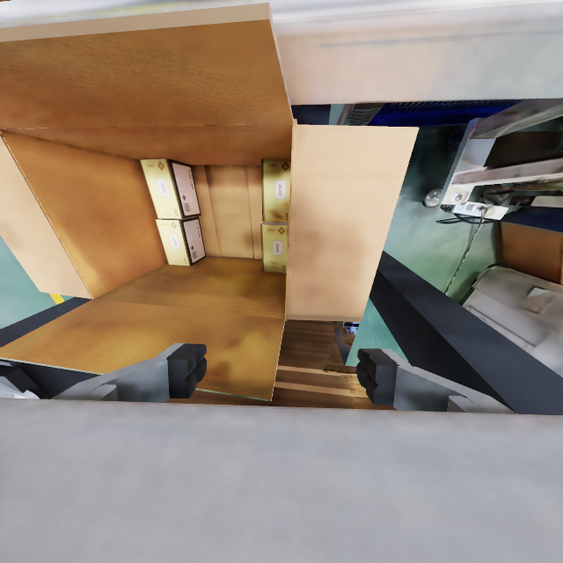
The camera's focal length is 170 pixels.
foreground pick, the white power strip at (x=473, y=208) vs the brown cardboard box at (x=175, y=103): brown cardboard box
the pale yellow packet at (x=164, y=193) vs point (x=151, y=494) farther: pale yellow packet at (x=164, y=193)
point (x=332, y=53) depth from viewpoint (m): 0.102
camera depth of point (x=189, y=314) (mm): 277
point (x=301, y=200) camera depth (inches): 7.6
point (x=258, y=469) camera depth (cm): 2.6
